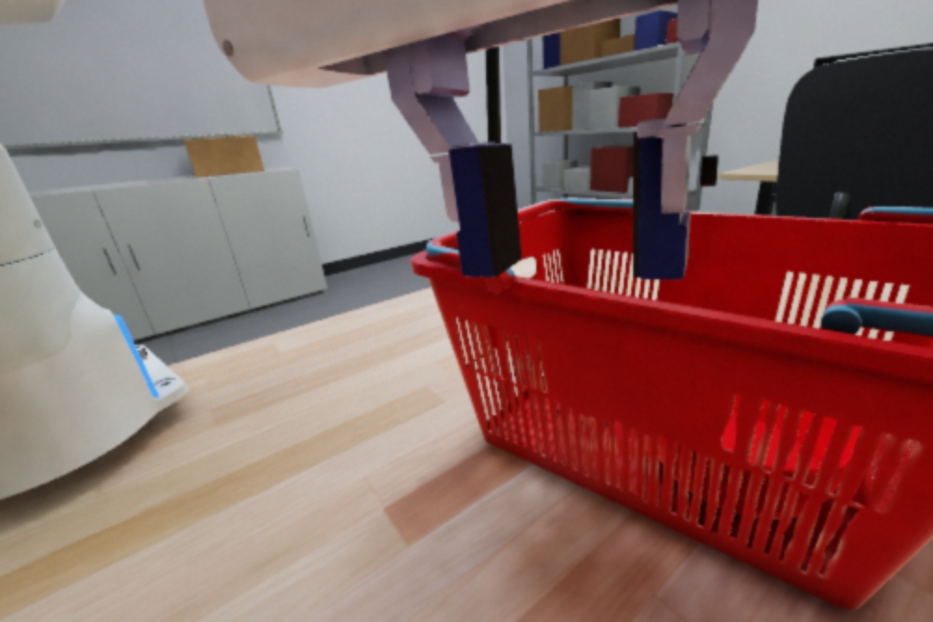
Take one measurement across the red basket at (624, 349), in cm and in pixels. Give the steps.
Real size ≈ 22.9 cm
Opposite edges: (775, 577), (784, 216)
Size in the image = √((784 - 775)² + (577 - 216)²) = 361 px
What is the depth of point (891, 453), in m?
0.152
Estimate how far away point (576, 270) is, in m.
0.402
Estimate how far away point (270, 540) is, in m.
0.255
